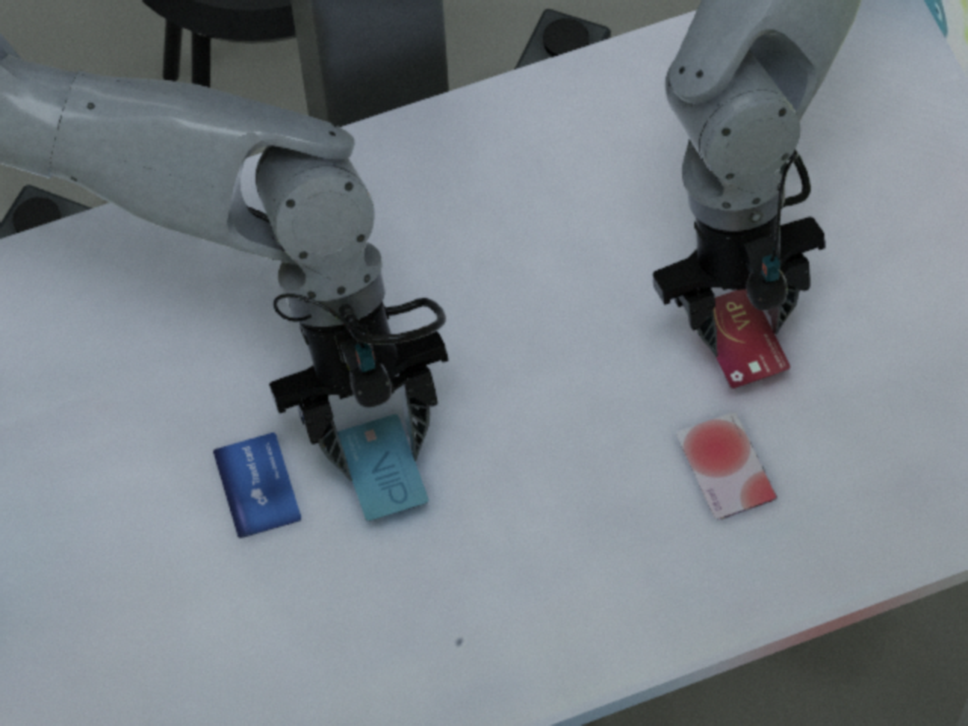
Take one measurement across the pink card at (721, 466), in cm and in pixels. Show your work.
True size ≈ 5.5 cm
Endpoints: (695, 479), (754, 452)
Size in the image = √((754 − 695)² + (479 − 452)²) = 65 px
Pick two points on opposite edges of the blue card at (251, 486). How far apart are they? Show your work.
True size ≈ 5.4 cm
Endpoints: (225, 494), (288, 475)
Size in the image = √((288 − 225)² + (494 − 475)²) = 66 px
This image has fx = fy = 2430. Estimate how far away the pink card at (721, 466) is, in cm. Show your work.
Depth = focal length × true size ÷ size in the image = 2430 × 5.5 ÷ 65 = 205.6 cm
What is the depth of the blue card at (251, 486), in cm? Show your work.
Depth = focal length × true size ÷ size in the image = 2430 × 5.4 ÷ 66 = 198.8 cm
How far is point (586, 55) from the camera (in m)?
2.21
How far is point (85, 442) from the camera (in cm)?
202.9
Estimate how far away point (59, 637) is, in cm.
194.3
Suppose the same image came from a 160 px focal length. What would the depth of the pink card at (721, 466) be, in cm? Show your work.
Depth = focal length × true size ÷ size in the image = 160 × 5.5 ÷ 65 = 13.5 cm
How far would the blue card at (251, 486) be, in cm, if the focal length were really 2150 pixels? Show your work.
Depth = focal length × true size ÷ size in the image = 2150 × 5.4 ÷ 66 = 175.9 cm
